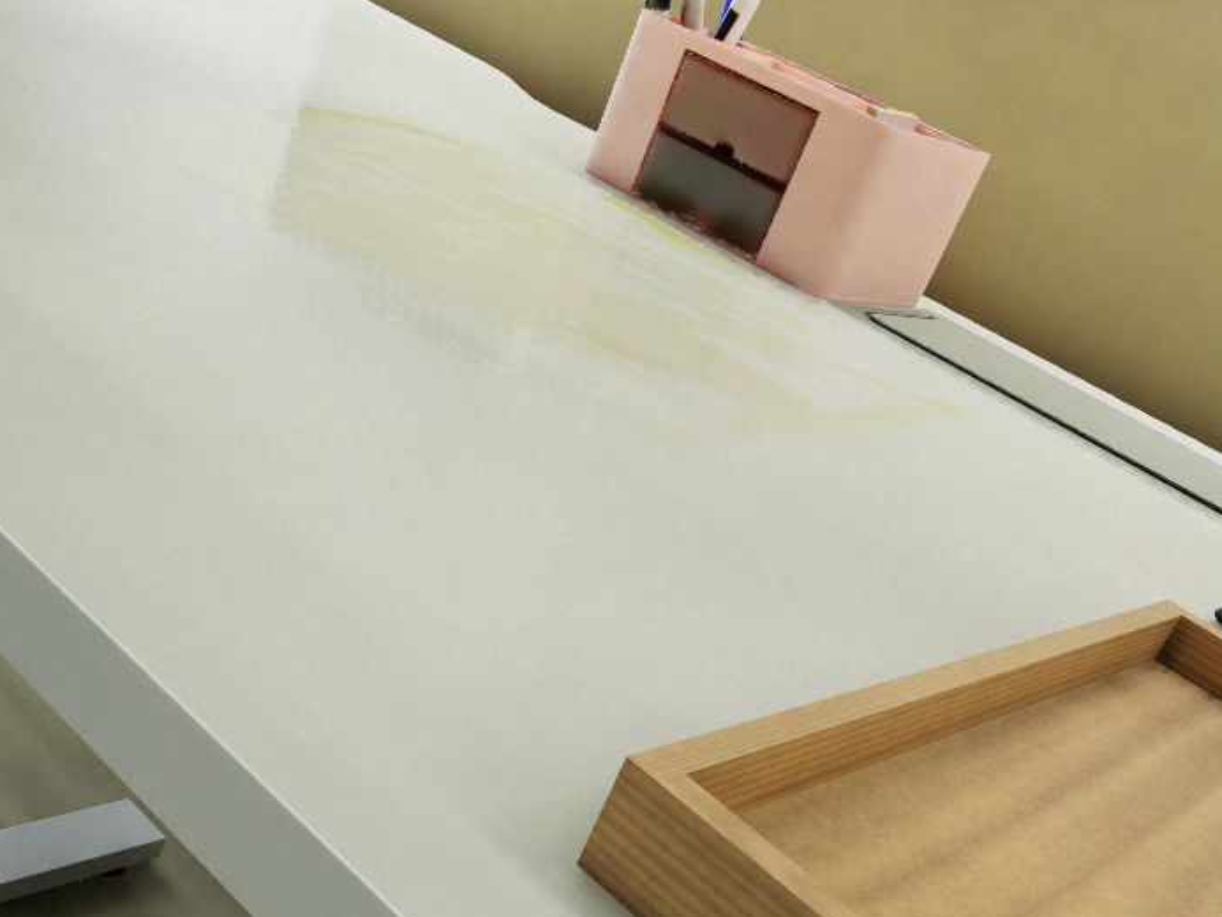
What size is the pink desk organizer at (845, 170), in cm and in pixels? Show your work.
Physical size ~ 22.6 cm
Edge pixels: (612, 91), (946, 246)
Size in pixels = sqrt((946 - 612)**2 + (246 - 91)**2) = 368 px
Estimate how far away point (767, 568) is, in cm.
44.6
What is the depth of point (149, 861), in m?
1.528
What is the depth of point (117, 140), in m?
0.592
